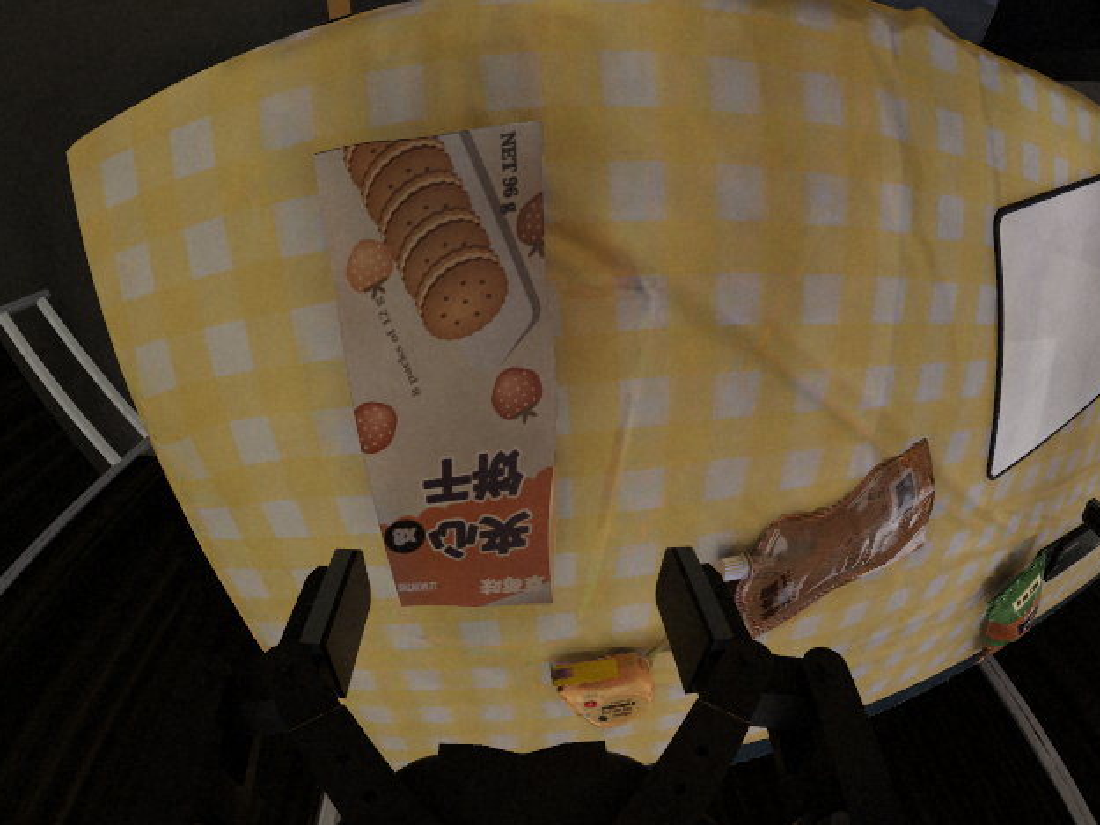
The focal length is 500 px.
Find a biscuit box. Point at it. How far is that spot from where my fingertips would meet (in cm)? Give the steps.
Where the fingertips would meet: pixel (514, 561), depth ≈ 14.3 cm
Biscuit box: pixel (465, 301), depth ≈ 18.2 cm
Forward = object depth - fingertip depth = 18.2 - 14.3 = 3.9 cm
Right of the fingertips ≈ -1.7 cm
Down from the fingertips ≈ -8.5 cm
Distance = √(forward² + right² + down²) = √(3.9² + (-1.7)² + (-8.5)²) = 9.5 cm
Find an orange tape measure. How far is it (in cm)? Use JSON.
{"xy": [613, 690], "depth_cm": 31.3}
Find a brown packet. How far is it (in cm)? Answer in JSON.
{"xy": [896, 493], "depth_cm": 27.3}
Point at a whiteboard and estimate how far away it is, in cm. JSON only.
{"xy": [1049, 275], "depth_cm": 20.6}
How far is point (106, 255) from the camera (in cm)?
21.6
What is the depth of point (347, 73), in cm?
18.6
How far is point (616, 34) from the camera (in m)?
0.18
